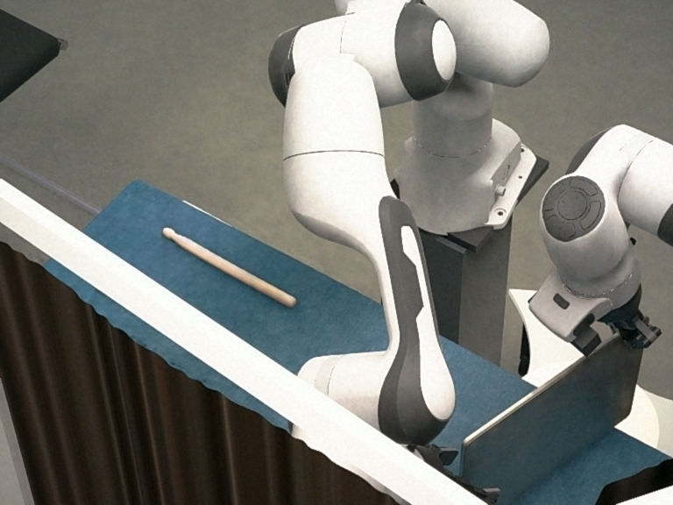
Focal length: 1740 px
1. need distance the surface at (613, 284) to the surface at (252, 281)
0.66 m
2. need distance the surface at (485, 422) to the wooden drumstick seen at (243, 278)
0.40 m
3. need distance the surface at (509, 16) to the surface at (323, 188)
0.48 m
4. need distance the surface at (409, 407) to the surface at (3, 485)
0.47 m
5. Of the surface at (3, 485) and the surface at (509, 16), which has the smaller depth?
the surface at (3, 485)
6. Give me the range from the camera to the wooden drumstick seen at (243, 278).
2.42 m
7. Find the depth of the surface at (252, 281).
2.41 m
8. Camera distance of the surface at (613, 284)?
1.90 m
